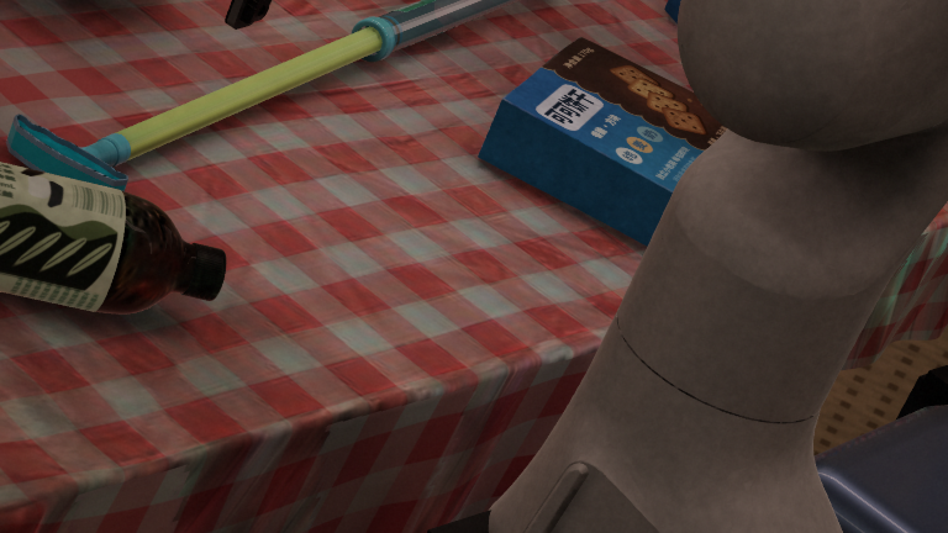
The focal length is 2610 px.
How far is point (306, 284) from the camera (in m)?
1.497
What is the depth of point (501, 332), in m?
1.536
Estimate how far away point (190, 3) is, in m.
1.772
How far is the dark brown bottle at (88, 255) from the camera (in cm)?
135.7
